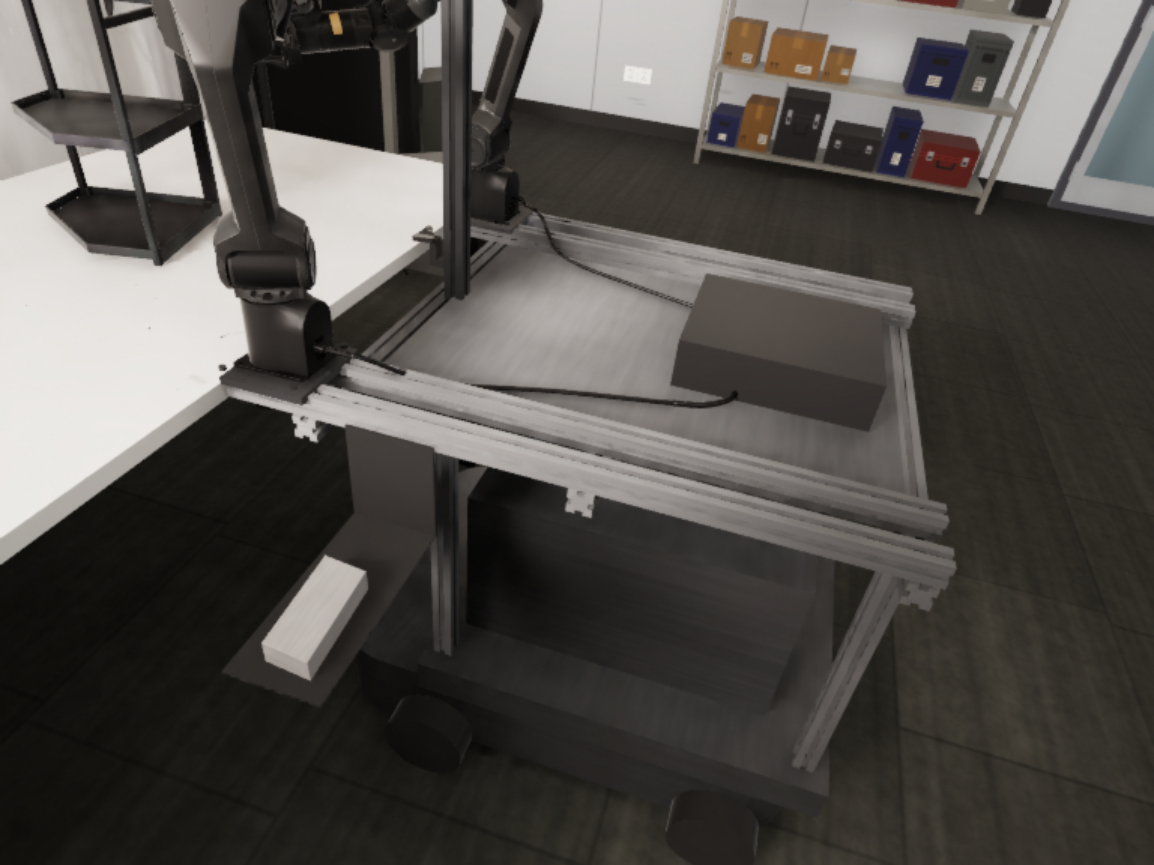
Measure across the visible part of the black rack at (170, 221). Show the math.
Real size: about 23.1 cm
Edge pixels: (51, 140), (202, 111)
Size in pixels = sqrt((202 - 51)^2 + (140 - 111)^2) = 154 px
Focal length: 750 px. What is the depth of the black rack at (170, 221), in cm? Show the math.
Depth = focal length * real size / size in pixels = 750 * 23.1 / 154 = 112.5 cm
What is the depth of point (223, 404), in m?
2.100
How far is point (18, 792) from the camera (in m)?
1.209
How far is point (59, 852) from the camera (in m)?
1.143
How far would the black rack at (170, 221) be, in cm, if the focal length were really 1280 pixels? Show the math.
Depth = focal length * real size / size in pixels = 1280 * 23.1 / 154 = 192.0 cm
